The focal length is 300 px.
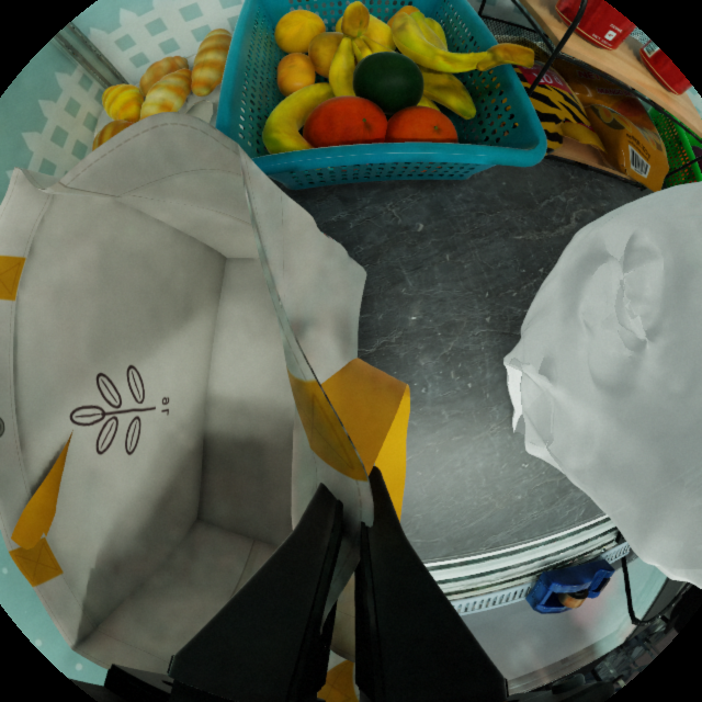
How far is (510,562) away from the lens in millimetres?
286

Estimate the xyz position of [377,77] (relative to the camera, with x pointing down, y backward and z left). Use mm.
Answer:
(-232, -177, -23)

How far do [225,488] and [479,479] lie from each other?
27.6cm

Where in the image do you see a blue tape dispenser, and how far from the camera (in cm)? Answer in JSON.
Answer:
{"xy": [565, 588], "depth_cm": 23.7}

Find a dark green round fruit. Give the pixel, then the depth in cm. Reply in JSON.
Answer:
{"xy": [384, 77], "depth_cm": 17.6}

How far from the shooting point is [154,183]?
0.075m

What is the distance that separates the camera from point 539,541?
0.930 feet

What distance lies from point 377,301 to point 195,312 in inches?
6.67

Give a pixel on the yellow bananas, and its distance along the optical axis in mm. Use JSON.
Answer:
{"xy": [423, 35], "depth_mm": 189}

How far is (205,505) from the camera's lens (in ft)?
0.921

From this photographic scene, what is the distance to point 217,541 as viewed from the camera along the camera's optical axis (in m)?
0.261

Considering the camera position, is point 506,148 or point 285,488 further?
point 285,488

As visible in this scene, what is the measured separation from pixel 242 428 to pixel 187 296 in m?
0.139

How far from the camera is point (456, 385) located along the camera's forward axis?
27.5 centimetres

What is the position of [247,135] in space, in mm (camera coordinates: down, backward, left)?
(-178, -191, 86)

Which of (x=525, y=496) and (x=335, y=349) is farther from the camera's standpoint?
(x=525, y=496)

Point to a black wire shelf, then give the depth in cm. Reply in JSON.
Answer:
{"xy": [534, 85], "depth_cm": 14.6}

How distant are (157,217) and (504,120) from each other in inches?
11.80

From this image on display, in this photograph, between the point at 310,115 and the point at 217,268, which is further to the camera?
the point at 217,268

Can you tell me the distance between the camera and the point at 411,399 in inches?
10.90

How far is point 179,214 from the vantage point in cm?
17.3
